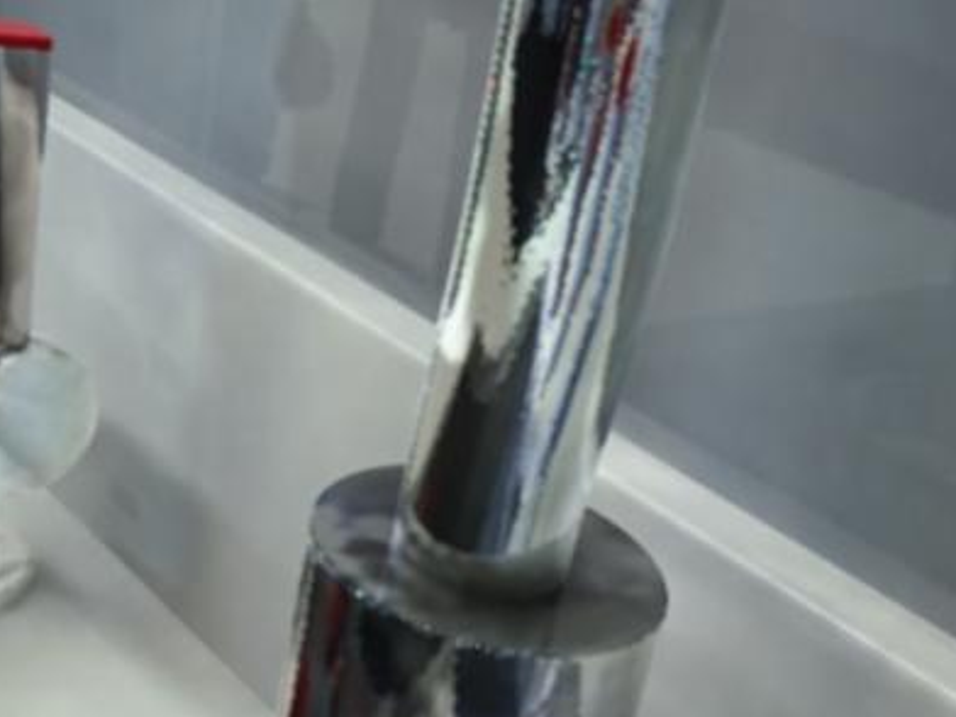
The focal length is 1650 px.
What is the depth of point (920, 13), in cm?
23.8
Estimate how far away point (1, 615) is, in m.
0.41
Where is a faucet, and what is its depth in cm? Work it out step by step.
Pixel: (576, 213)
Opposite edges: (468, 181), (672, 230)
Apparent span = √((672 - 468)² + (230 - 181)²) = 210 px
Physical span ≈ 2.7 cm
Depth = focal length × physical span / apparent span = 1650 × 2.7 / 210 = 21.2 cm
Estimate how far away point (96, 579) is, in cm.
43.0
